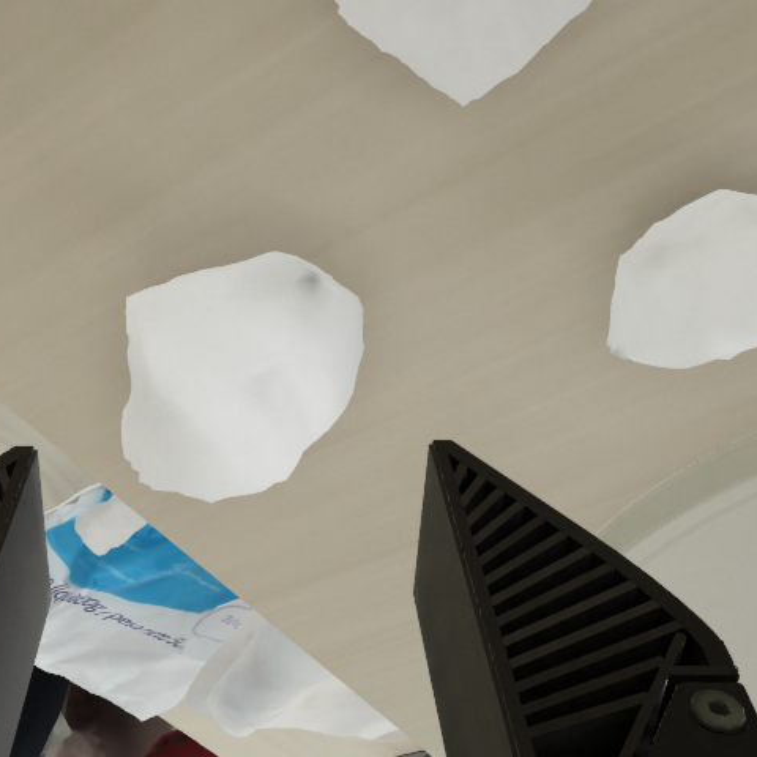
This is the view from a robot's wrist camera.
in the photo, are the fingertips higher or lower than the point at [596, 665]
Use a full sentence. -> In the photo, the fingertips appear higher than the point at [596, 665].
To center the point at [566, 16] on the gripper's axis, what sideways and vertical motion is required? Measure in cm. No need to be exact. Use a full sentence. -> The sideways and vertical offset from the gripper's axis to the point at [566, 16] is 4 centimeters right and 6 centimeters up.
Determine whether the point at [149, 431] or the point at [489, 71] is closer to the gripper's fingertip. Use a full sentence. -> Among the point at [149, 431] and the point at [489, 71], the end effector's fingertips are closer to the point at [149, 431].
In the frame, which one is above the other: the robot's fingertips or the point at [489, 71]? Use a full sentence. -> In the frame, the point at [489, 71] is above the robot's fingertips.
